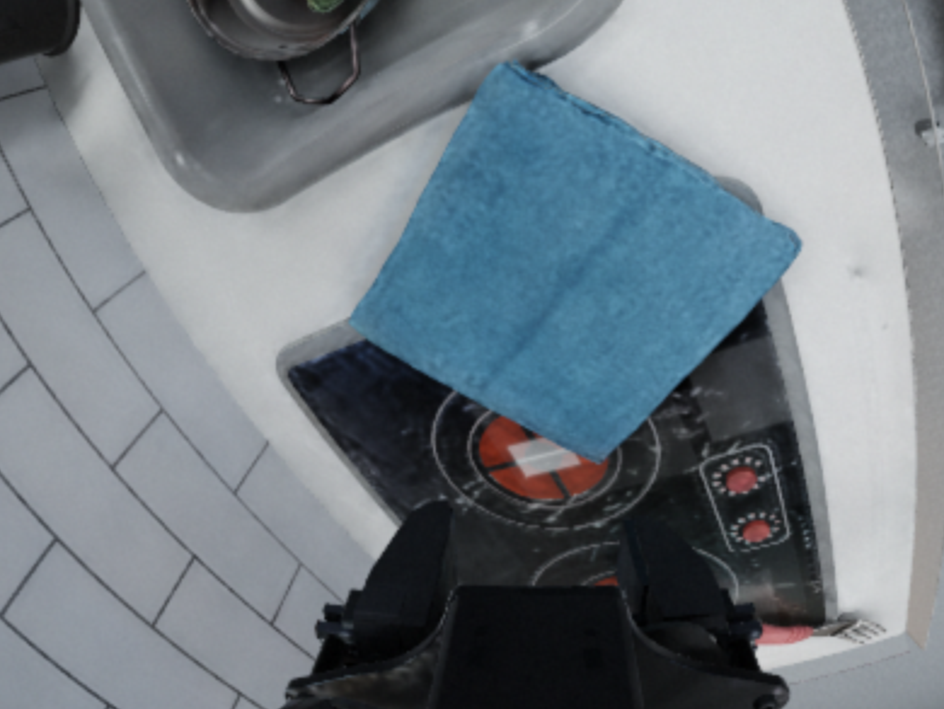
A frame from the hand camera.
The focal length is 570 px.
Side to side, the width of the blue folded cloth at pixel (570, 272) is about 103 millimeters.
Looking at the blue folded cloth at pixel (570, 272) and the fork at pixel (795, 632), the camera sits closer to the blue folded cloth.
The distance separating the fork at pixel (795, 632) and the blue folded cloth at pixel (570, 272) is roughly 243 millimeters.
